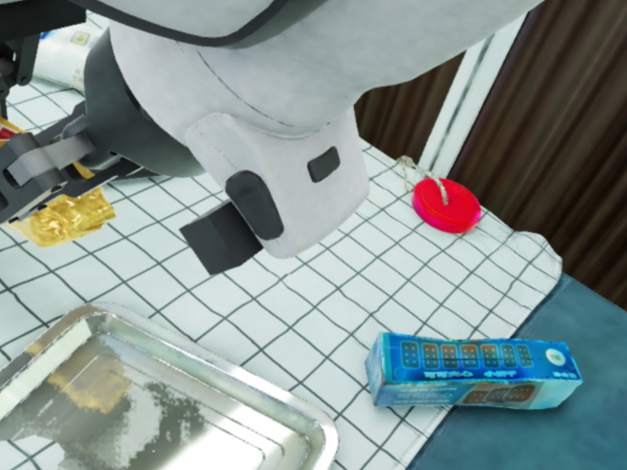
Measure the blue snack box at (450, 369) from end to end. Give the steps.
Real size ≈ 20.6 cm
Edge pixels: (365, 368), (579, 372)
Size in the image = √((579 − 365)² + (372 − 368)²) = 214 px
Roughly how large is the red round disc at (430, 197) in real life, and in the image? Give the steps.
Real size ≈ 11.0 cm
Edge pixels: (404, 183), (477, 222)
Size in the image = √((477 − 404)² + (222 − 183)²) = 83 px
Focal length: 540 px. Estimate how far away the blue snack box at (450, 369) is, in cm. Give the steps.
Distance = focal length × real size / size in the image = 540 × 20.6 / 214 = 52.0 cm
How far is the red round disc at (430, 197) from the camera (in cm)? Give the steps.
Distance = focal length × real size / size in the image = 540 × 11.0 / 83 = 71.6 cm
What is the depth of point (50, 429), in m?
0.40
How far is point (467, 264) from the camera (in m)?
0.66
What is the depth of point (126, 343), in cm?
45.7
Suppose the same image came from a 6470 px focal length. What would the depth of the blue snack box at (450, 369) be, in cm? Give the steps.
Distance = focal length × real size / size in the image = 6470 × 20.6 / 214 = 622.8 cm
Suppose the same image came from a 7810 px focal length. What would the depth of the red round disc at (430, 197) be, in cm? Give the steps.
Distance = focal length × real size / size in the image = 7810 × 11.0 / 83 = 1035.1 cm
